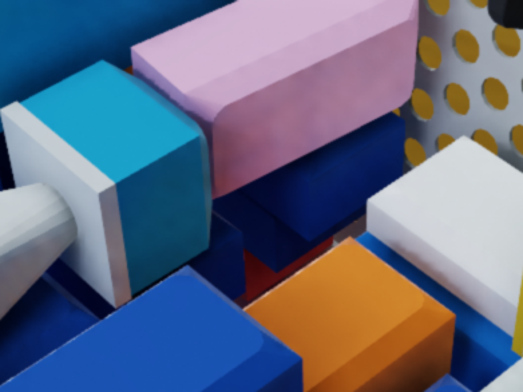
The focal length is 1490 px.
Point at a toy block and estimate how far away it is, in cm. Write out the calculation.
Pixel: (109, 218)
Opposite edges: (4, 107), (90, 286)
Size in pixels = √((90 − 4)² + (286 − 107)²) = 199 px
Physical size ≈ 4.1 cm
Distance = focal length × physical size / size in pixels = 1490 × 4.1 / 199 = 30.7 cm
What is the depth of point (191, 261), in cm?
32.2
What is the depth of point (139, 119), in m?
0.30
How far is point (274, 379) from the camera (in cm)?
26.8
